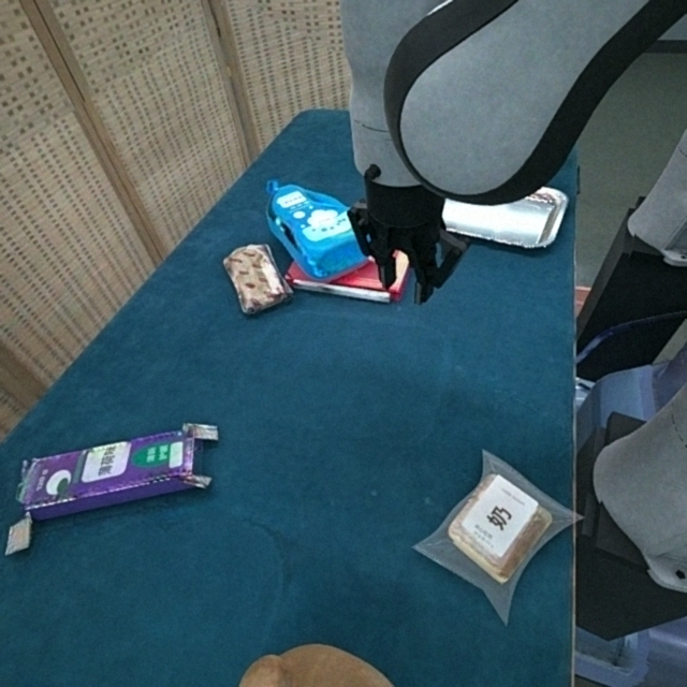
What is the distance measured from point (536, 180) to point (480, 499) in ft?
1.11

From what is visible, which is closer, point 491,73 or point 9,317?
point 491,73

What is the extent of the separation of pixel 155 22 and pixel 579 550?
52.91 inches

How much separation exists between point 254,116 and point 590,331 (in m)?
1.16

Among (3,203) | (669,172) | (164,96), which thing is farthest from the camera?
(164,96)

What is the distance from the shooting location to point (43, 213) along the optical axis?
0.88 m

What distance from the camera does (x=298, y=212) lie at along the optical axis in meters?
0.74

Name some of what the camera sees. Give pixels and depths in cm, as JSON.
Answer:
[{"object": "blue detergent bottle", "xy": [316, 230], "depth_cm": 70.0}, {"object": "purple carton", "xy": [38, 492], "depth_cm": 50.3}, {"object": "bagged bread", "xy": [516, 508], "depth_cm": 43.9}, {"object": "packet", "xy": [263, 280], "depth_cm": 72.7}]

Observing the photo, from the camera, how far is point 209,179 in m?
1.34

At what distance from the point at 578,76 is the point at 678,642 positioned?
84.4 centimetres

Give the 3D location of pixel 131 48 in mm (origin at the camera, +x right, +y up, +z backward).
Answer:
(-486, 676, -997)

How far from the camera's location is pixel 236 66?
4.174 feet

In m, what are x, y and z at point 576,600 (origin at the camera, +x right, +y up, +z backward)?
(0.322, -0.355, -0.600)

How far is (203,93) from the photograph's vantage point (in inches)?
48.42

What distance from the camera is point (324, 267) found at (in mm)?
685

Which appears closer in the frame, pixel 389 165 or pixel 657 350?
pixel 389 165

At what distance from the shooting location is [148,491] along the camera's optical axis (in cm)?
51.2

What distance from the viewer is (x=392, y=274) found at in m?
0.51
